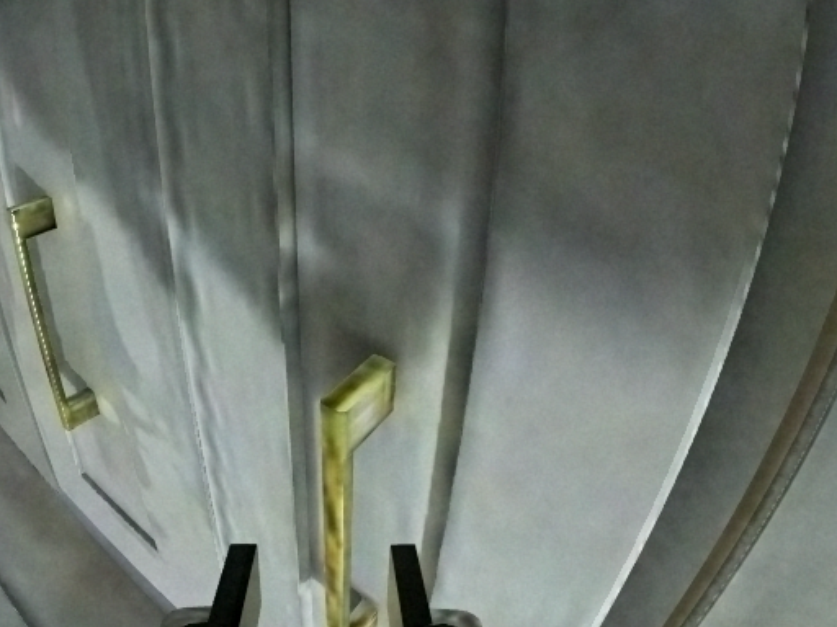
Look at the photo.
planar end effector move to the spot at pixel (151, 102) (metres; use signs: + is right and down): -0.062, -0.136
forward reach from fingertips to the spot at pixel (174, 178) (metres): 0.070
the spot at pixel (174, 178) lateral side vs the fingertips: left
